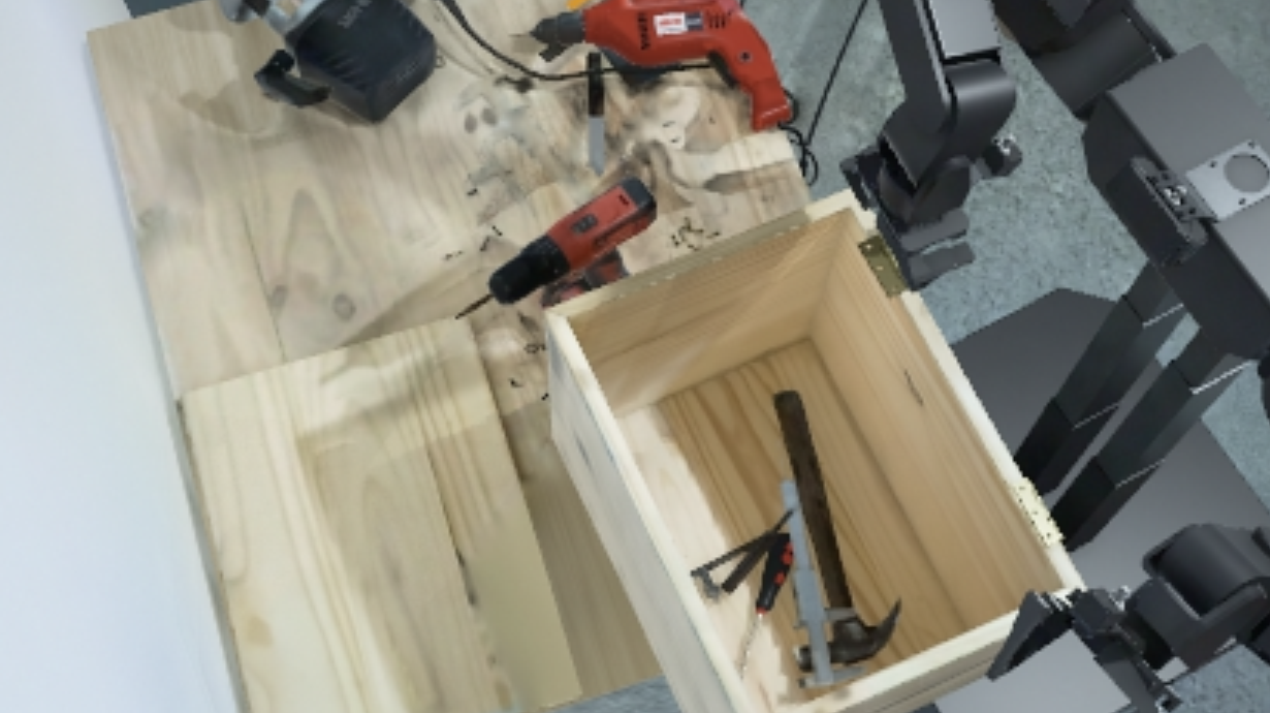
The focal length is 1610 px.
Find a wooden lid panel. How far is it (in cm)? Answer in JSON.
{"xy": [320, 525], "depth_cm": 179.4}
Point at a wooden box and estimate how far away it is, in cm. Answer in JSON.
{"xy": [735, 317], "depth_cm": 172.7}
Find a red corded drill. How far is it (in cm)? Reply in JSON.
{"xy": [713, 13], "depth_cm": 200.2}
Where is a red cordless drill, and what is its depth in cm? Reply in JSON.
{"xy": [568, 243], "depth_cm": 168.8}
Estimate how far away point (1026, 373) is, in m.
2.525
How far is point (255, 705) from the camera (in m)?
1.719
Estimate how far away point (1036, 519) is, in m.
1.474
